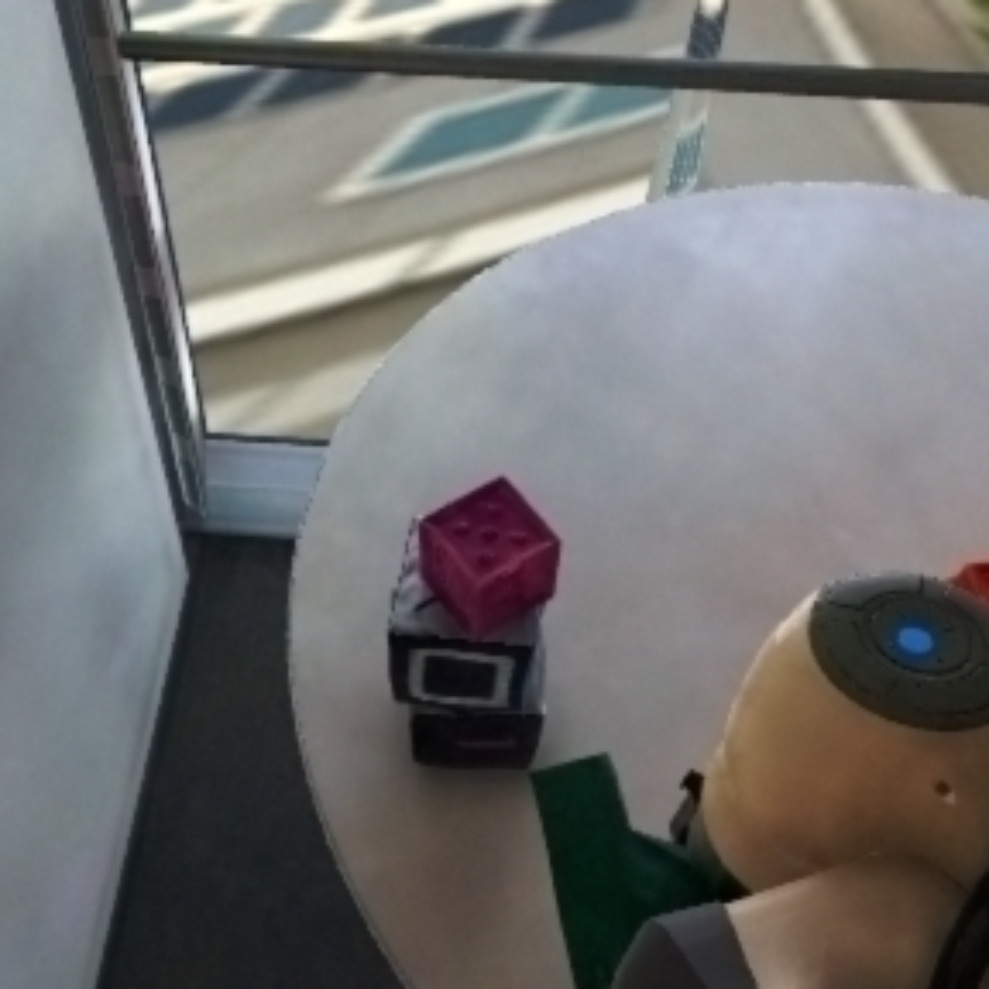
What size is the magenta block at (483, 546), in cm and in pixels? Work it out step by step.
Real size ≈ 7.4 cm
Edge pixels: (456, 501), (524, 614)
Apparent size = sqrt((524 - 456)^2 + (614 - 501)^2) = 132 px
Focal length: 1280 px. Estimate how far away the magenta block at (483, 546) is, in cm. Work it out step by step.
Depth = focal length * real size / apparent size = 1280 * 7.4 / 132 = 71.8 cm
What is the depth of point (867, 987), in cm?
37.2
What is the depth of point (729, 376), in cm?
102.4
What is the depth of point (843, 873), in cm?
41.5
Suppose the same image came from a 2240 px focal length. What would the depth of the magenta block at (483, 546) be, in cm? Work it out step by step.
Depth = focal length * real size / apparent size = 2240 * 7.4 / 132 = 125.6 cm
